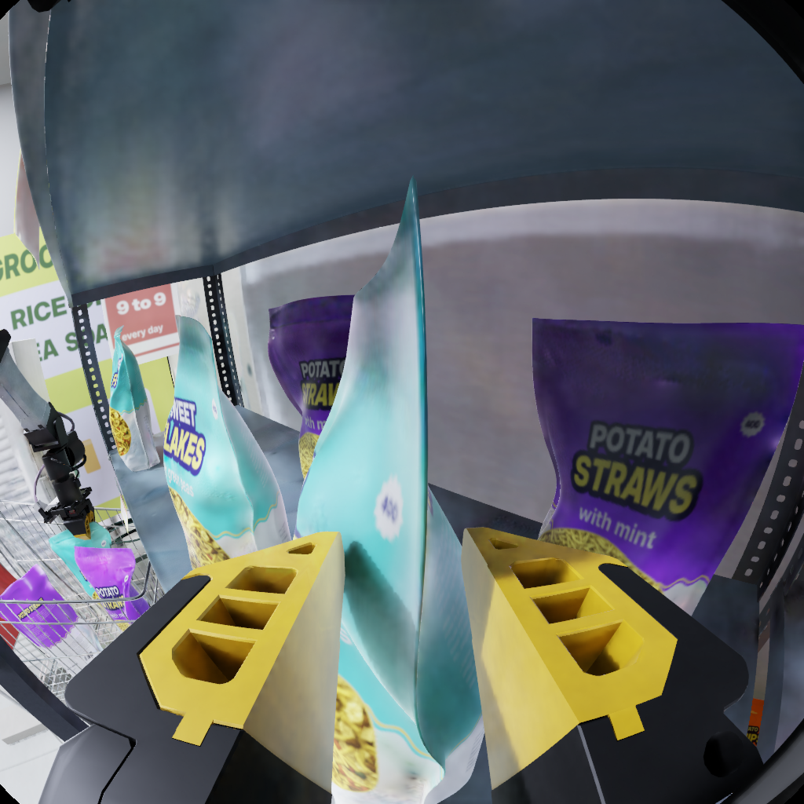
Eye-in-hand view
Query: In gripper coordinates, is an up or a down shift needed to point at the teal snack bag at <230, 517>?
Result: Down.
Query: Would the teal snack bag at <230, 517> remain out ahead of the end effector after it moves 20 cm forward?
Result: No.
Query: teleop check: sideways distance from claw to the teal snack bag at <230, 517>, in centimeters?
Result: Left by 12.9 cm.
